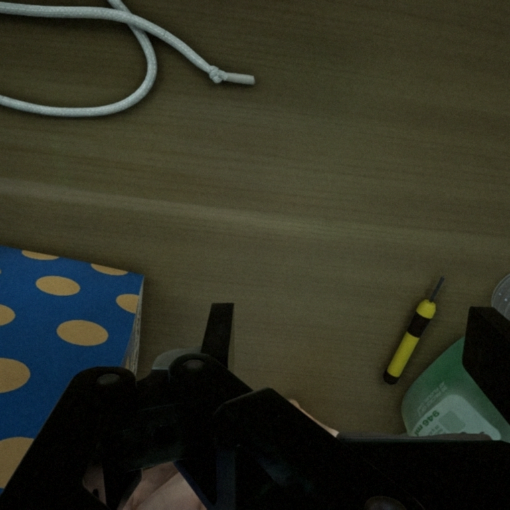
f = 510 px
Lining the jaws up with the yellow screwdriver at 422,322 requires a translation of 0.103 metres right and 0.098 metres down.
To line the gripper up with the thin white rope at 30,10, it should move 0.170 metres left and 0.124 metres up.
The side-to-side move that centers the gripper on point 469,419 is 0.121 metres right.
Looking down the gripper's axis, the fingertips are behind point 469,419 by 0.148 metres.
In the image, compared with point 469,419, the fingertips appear higher.
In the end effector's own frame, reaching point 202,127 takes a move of 0.067 metres left, 0.053 metres up and 0.209 metres forward.
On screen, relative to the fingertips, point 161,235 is higher.
